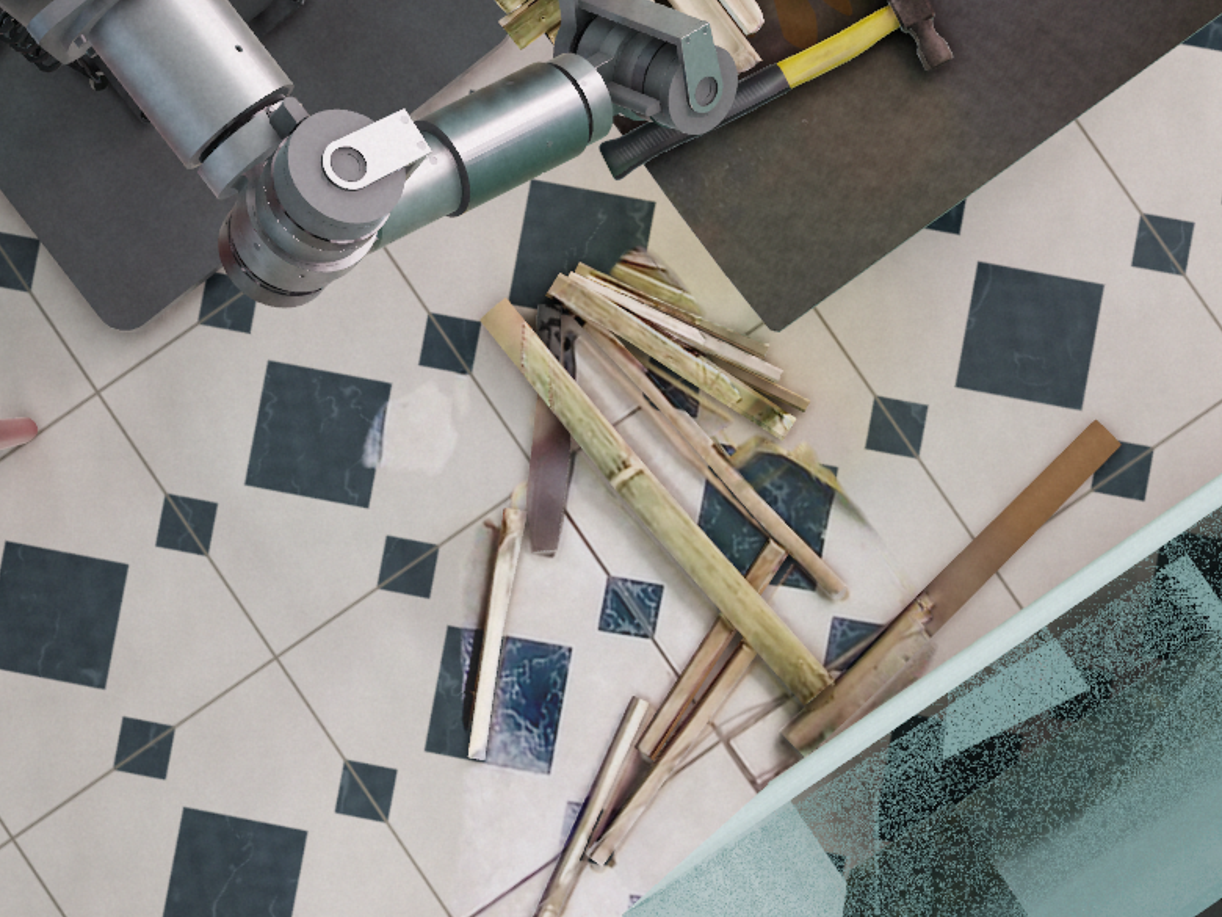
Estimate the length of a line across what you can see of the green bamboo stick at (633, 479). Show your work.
Real size: about 47.2 cm
Endpoints: (488, 310), (818, 694)
Apparent size = sqrt((818 - 488)^2 + (694 - 310)^2) = 506 px
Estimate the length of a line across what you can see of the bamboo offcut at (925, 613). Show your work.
Real size: about 41.5 cm
Endpoints: (792, 746), (1110, 432)
Apparent size = sqrt((1110 - 792)^2 + (746 - 432)^2) = 447 px
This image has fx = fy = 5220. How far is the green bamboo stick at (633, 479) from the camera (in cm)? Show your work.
Distance from the camera = focal length * real size / apparent size = 5220 * 47.2 / 506 = 486.9 cm
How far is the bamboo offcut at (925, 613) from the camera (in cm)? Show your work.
Distance from the camera = focal length * real size / apparent size = 5220 * 41.5 / 447 = 484.6 cm
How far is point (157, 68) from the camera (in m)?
3.901
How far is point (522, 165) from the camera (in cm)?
406.8
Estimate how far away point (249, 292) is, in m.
3.964
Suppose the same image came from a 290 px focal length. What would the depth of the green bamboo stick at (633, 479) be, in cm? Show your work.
Distance from the camera = focal length * real size / apparent size = 290 * 47.2 / 506 = 27.1 cm
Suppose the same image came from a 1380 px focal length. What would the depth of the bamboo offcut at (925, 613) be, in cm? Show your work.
Distance from the camera = focal length * real size / apparent size = 1380 * 41.5 / 447 = 128.1 cm
